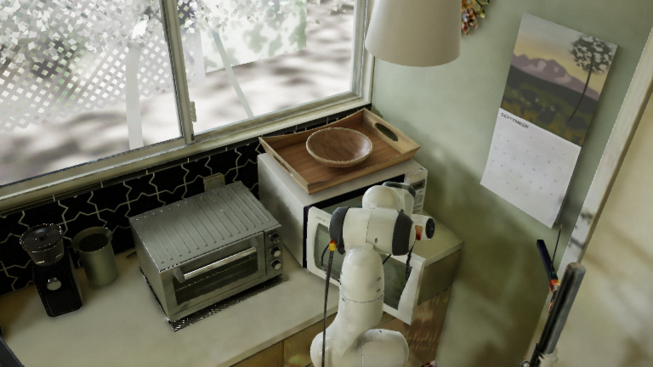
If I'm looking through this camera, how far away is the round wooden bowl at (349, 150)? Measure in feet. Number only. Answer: 6.7
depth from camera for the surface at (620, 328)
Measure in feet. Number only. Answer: 5.4
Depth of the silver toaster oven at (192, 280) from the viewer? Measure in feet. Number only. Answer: 5.4
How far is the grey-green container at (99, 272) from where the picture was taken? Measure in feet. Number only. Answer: 5.9
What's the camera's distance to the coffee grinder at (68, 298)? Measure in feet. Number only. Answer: 5.6
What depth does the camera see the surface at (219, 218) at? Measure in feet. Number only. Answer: 5.8
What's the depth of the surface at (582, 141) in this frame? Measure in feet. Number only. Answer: 5.0
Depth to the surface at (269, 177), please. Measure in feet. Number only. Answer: 6.4
